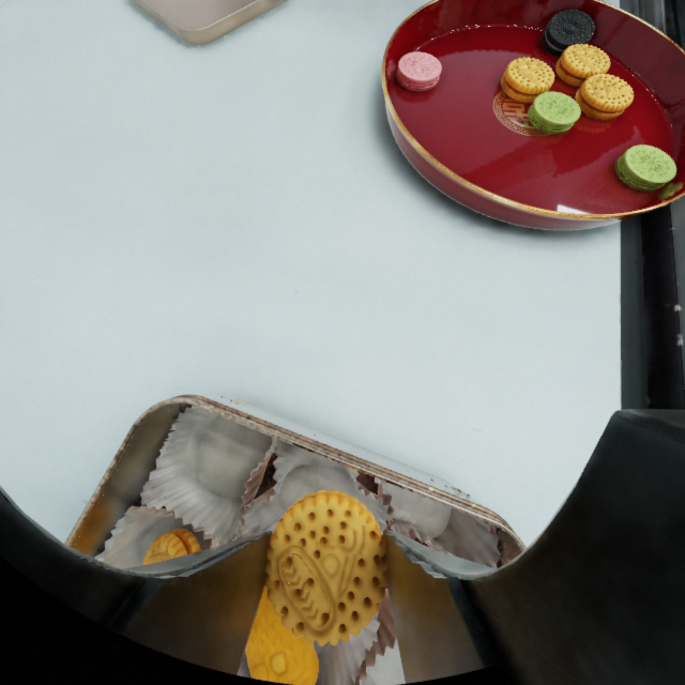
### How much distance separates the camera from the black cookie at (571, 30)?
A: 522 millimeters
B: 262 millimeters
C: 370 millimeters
B

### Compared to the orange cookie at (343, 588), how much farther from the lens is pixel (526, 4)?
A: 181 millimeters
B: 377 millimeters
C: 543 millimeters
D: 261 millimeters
A

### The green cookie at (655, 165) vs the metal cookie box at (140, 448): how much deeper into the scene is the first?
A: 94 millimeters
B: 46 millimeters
A

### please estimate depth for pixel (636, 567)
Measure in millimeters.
18 millimeters

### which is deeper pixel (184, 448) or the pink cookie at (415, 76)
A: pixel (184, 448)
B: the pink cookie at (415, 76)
B

